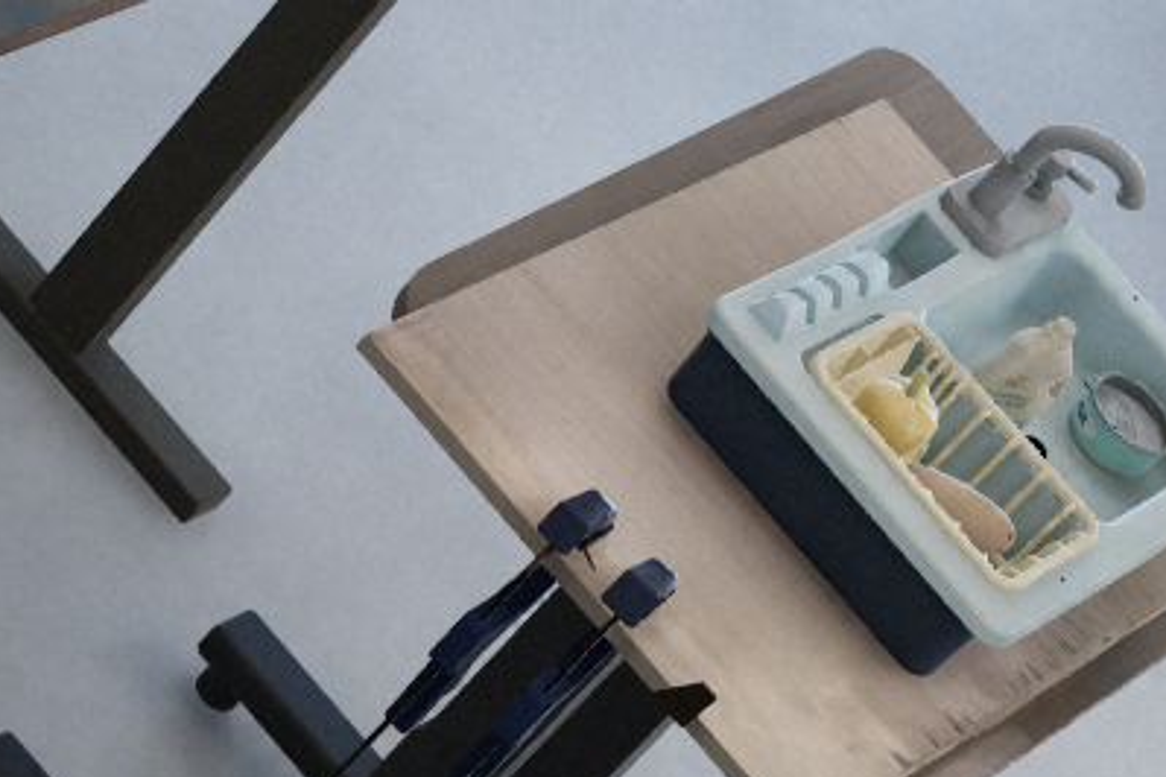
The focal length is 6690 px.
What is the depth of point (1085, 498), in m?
4.127
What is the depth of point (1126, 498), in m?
4.156
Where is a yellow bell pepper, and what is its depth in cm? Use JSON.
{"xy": [895, 410], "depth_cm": 391.0}
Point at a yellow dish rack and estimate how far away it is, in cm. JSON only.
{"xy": [881, 340], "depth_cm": 400.1}
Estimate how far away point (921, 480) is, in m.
3.963
